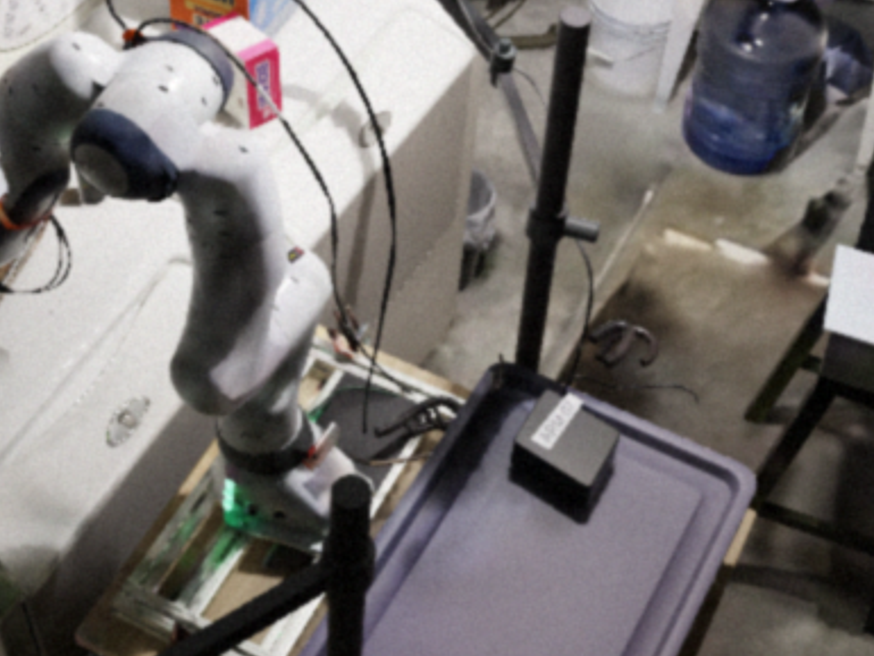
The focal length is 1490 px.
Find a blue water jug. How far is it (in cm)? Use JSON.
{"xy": [743, 35], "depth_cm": 330.6}
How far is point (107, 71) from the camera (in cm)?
160.6
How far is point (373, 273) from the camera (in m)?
2.65
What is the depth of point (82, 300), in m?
2.15
